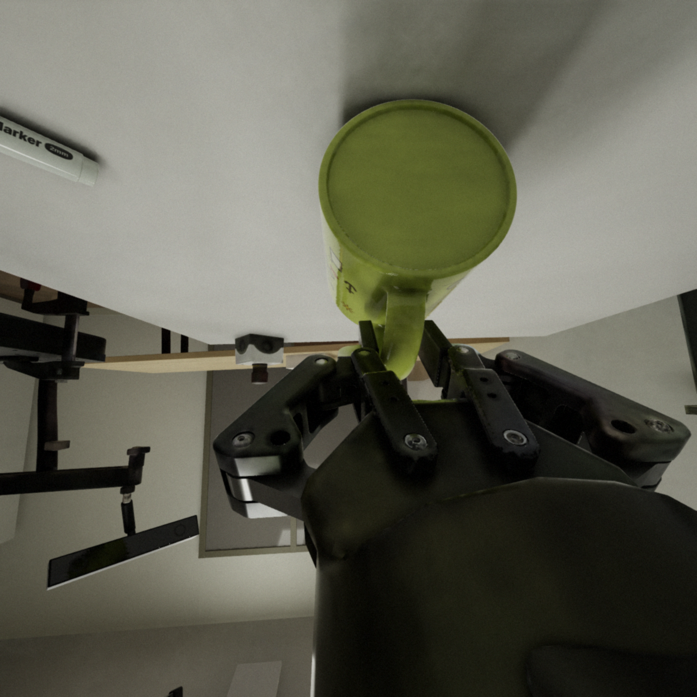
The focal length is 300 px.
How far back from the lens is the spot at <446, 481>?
The spot at <446, 481> sits about 0.073 metres away.
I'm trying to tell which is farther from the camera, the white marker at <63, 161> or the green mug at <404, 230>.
It would be the white marker.
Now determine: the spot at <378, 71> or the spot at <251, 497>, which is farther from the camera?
The more distant is the spot at <378, 71>.
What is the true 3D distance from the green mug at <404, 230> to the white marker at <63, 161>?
Best guess: 0.171 metres.
